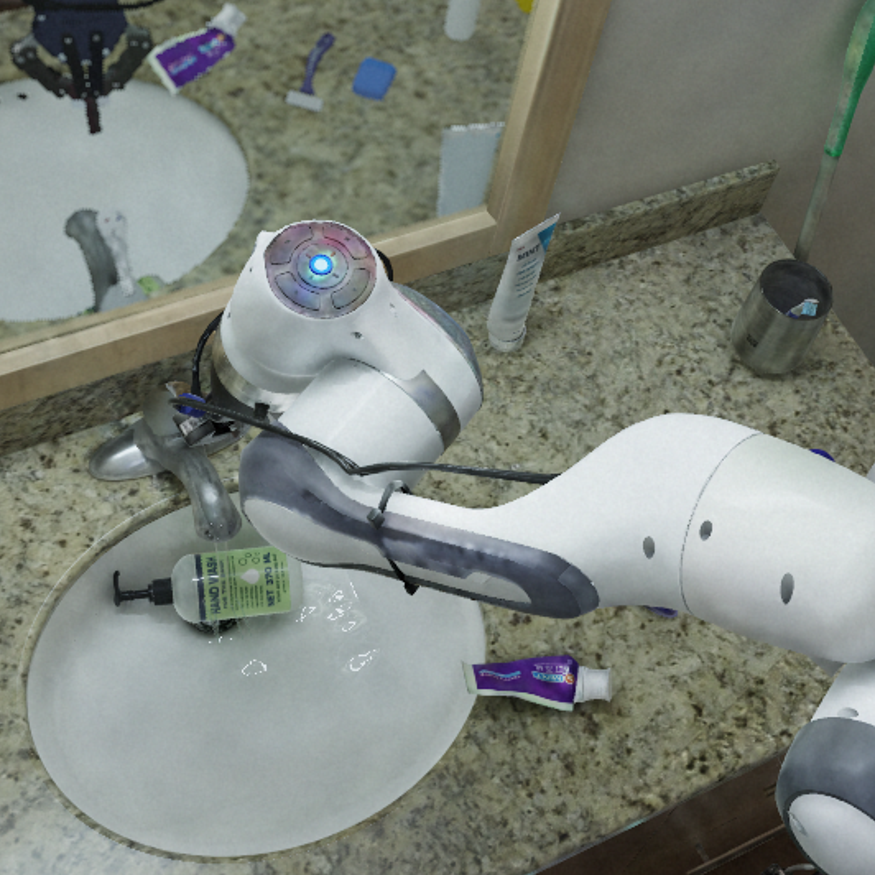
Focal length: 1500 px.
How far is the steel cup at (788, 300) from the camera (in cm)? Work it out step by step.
Physical size ≈ 12.3 cm
Endpoints: (755, 368), (807, 263)
Size in the image = √((807 - 755)² + (368 - 263)²) = 117 px
Distance from the camera = focal length × physical size / size in the image = 1500 × 12.3 / 117 = 157.7 cm
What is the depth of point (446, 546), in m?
0.86
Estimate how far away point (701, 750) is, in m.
1.37
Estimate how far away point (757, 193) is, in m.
1.70
